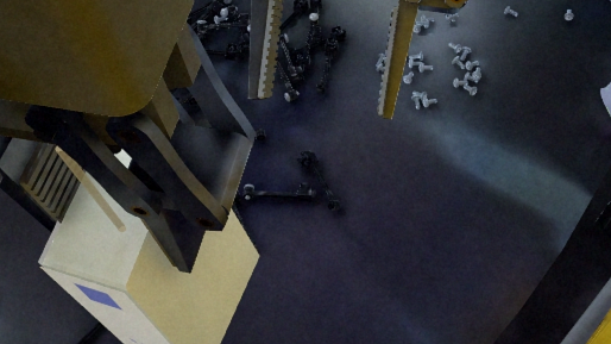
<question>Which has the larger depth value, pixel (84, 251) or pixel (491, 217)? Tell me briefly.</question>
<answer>I think pixel (491, 217).</answer>
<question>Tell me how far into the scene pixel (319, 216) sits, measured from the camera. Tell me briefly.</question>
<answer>Around 0.443 m.</answer>
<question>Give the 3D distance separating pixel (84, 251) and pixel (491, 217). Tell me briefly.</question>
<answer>~0.288 m</answer>
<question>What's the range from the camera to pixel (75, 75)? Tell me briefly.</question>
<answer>I'd say 0.126 m.</answer>
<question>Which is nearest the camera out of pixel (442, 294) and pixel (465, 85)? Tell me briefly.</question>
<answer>It's pixel (442, 294).</answer>
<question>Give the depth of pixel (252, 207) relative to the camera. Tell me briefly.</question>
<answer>About 0.451 m.</answer>
